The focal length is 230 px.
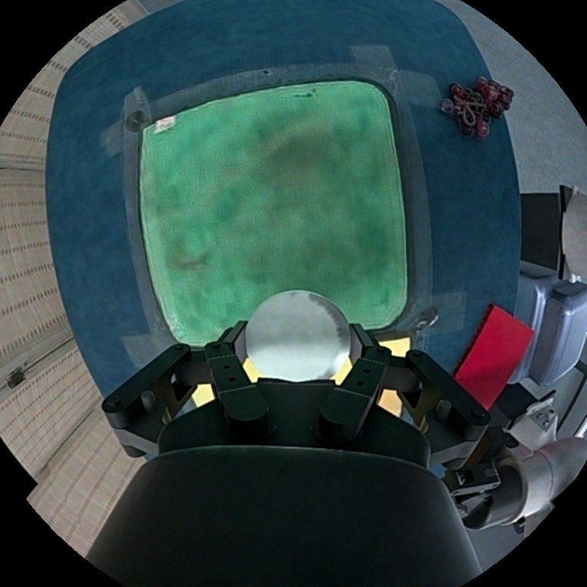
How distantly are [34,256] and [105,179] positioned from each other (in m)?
0.386

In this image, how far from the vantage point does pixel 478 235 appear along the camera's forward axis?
0.213 metres

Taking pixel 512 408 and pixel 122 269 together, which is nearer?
pixel 122 269

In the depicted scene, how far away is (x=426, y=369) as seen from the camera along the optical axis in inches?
3.40

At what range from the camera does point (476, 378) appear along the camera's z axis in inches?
10.26

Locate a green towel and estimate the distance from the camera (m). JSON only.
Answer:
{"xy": [238, 212], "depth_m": 0.213}

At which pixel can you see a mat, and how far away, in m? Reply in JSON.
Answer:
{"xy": [413, 218], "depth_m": 0.210}

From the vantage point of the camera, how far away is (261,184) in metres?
0.205

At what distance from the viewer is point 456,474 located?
0.116 metres

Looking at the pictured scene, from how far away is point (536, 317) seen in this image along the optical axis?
0.292 meters

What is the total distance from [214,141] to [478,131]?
29.3 centimetres

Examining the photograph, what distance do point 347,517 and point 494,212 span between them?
0.335 meters

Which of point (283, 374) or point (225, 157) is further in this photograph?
point (225, 157)

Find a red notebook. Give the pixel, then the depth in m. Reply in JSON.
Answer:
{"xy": [499, 355], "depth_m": 0.249}

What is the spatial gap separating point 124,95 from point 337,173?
0.999 feet

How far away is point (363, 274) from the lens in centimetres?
22.7

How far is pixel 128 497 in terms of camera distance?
0.019 m

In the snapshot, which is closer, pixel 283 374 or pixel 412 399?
pixel 412 399

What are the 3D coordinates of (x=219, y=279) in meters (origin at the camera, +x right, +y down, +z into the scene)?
(-0.076, -0.015, 0.232)

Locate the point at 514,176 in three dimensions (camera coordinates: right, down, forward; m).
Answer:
(0.304, -0.161, 0.185)
